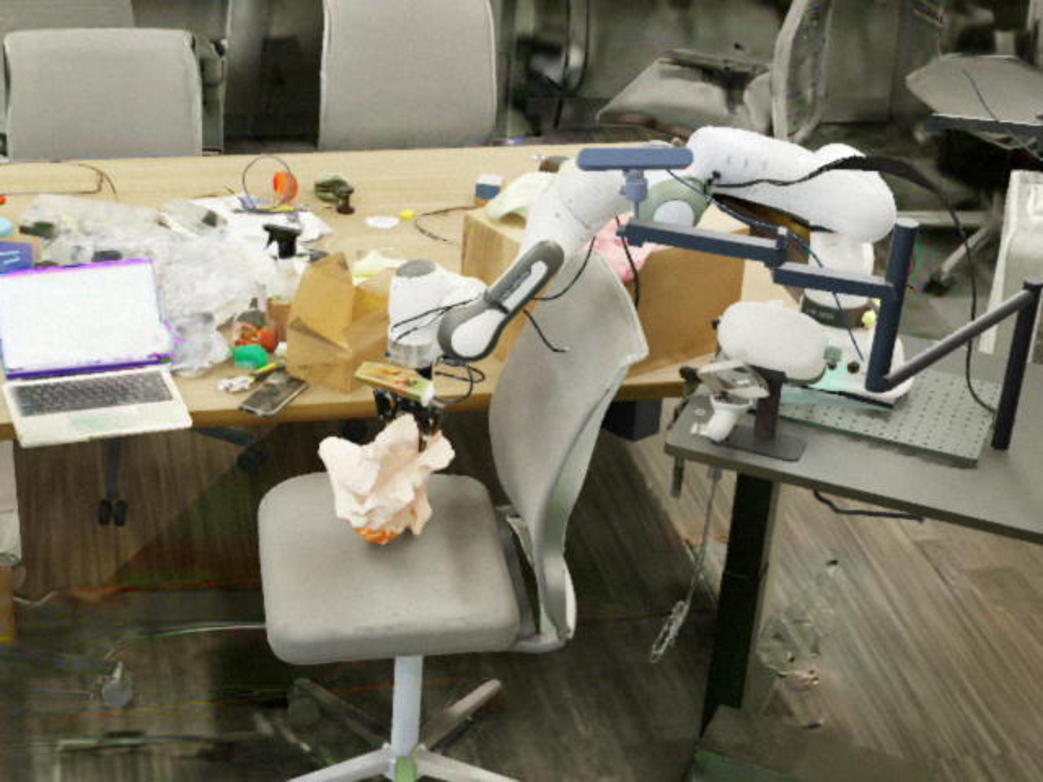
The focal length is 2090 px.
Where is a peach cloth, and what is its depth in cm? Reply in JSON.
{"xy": [370, 474], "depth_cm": 357.6}
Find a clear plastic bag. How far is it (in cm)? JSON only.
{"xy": [188, 279], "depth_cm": 408.1}
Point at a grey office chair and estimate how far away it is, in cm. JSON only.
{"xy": [339, 600], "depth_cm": 356.7}
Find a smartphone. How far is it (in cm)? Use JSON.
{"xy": [268, 408], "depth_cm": 382.9}
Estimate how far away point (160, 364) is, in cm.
393.2
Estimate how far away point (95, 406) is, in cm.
378.3
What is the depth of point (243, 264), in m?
4.201
